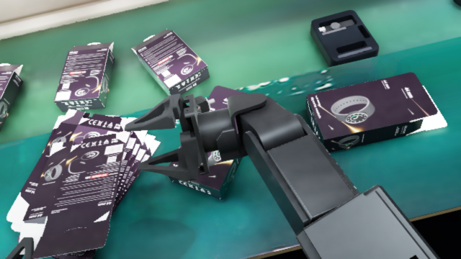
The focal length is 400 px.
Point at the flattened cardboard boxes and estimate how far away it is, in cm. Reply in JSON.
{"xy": [58, 214], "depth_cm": 59.1}
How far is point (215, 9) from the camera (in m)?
1.030
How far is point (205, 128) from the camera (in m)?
0.542
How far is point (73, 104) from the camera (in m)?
0.875
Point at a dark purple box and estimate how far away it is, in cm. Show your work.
Position in the image: (77, 93)
Endpoints: (62, 72), (110, 81)
Apparent size = sqrt((110 - 62)**2 + (81 - 72)**2) = 49 px
Physical size ~ 11.0 cm
Depth = focal length * physical size / apparent size = 400 * 11.0 / 49 = 89.8 cm
